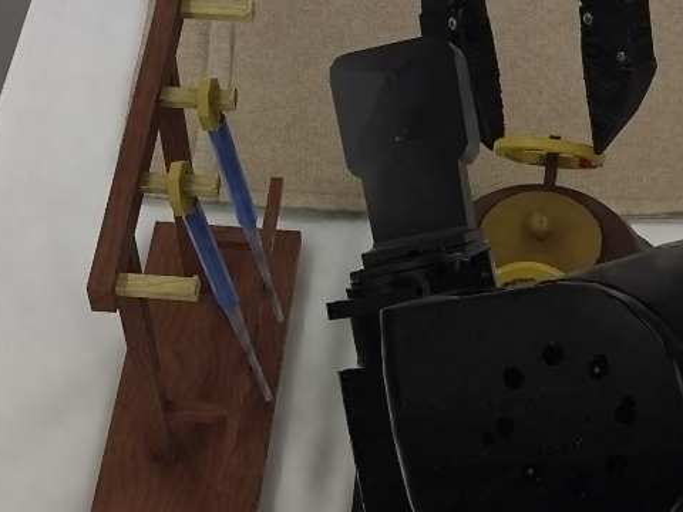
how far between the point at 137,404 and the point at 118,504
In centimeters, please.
6.5 cm
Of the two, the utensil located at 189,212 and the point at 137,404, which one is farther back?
the point at 137,404
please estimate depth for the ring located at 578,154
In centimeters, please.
93.4 cm
